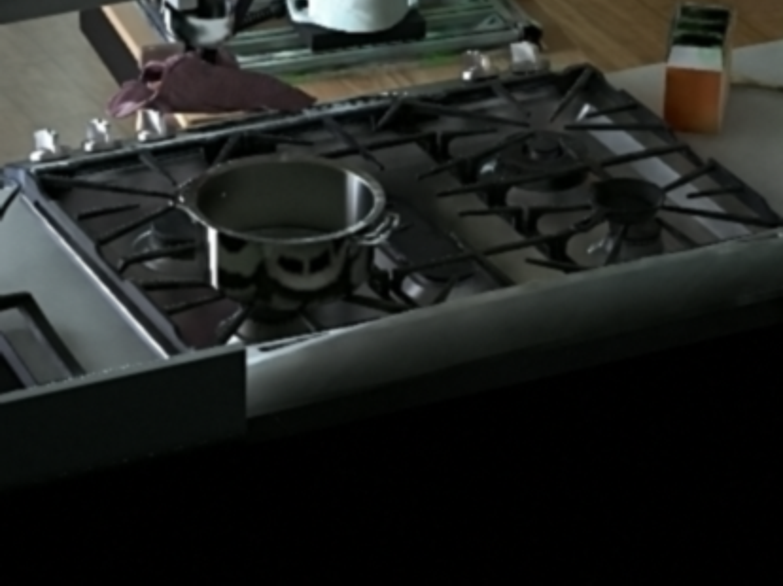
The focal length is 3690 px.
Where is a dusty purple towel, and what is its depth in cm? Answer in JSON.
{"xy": [239, 89], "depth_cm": 434.4}
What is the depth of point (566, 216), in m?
4.503
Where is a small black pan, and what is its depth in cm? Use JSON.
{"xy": [628, 199], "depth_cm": 437.8}
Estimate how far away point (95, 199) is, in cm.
444.9
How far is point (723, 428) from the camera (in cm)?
431.6
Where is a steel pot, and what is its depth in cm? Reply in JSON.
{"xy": [292, 239], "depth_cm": 424.6}
